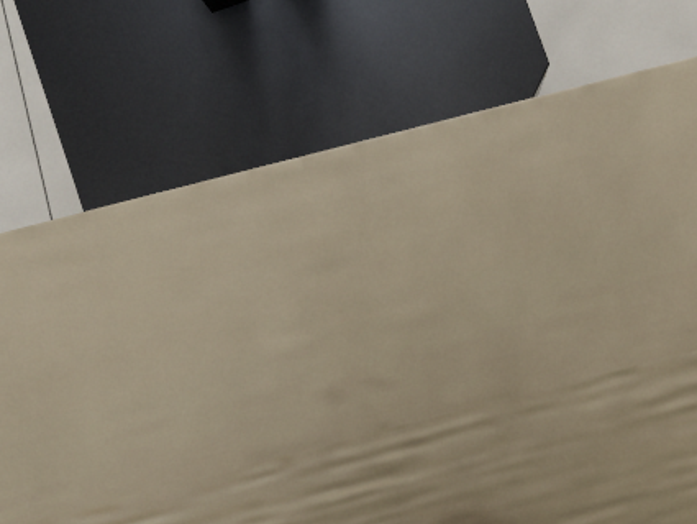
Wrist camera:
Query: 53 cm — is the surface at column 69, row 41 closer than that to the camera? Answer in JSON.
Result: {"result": false}
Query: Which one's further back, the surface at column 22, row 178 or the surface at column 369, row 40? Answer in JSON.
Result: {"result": "surface at column 22, row 178"}
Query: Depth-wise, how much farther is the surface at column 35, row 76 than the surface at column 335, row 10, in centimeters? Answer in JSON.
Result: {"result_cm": 39}
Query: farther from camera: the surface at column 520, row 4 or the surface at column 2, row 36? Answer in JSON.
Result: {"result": "surface at column 2, row 36"}
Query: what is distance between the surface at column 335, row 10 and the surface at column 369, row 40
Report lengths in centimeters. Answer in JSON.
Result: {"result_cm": 6}
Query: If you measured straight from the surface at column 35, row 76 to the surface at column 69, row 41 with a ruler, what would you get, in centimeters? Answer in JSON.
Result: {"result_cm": 37}
